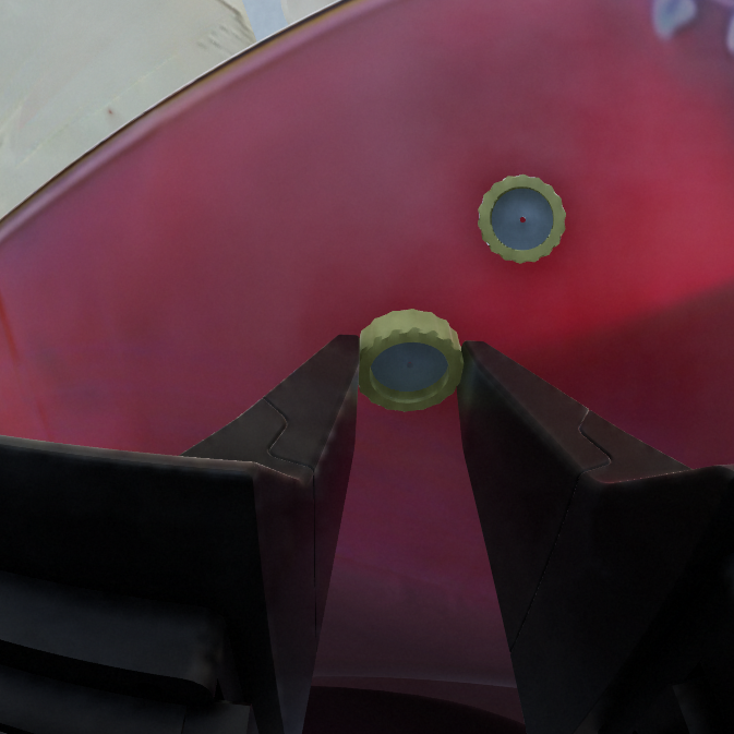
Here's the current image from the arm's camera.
camera to the yellow ring cap seen at <402, 326> distance pls 101 millimetres.
camera to the spot at pixel <692, 714> distance pls 38 millimetres.
camera to the spot at pixel <486, 419> distance pls 90 millimetres.
camera to the spot at pixel <572, 624> distance pls 61 millimetres.
camera to the spot at pixel <444, 708> distance pls 173 millimetres.
